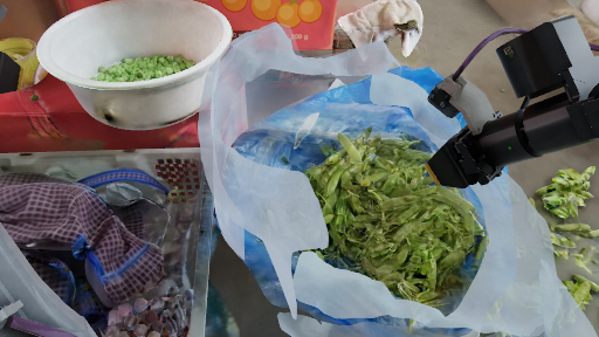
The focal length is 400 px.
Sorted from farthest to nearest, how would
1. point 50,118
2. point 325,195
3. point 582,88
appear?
1. point 50,118
2. point 325,195
3. point 582,88

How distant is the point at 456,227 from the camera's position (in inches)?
22.10

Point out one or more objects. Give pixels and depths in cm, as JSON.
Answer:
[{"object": "pea pod", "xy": [388, 164], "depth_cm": 60.1}]

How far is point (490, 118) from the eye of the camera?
481 mm

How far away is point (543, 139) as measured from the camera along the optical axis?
40.8 centimetres

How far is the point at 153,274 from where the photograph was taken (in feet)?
1.817

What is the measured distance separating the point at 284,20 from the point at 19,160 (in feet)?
1.678

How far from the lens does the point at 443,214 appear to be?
559 mm

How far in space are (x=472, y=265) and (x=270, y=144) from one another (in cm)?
34.1

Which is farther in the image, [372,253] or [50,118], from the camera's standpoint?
[50,118]

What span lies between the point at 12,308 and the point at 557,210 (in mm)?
917

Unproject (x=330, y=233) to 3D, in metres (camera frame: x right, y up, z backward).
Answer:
(0.045, -0.094, -0.576)

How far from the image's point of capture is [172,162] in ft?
2.203

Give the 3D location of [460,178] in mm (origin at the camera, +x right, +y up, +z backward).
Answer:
(200, -12, -491)

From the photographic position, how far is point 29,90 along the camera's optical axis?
662 millimetres

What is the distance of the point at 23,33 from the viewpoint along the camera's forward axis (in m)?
0.721

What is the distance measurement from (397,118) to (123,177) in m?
0.482
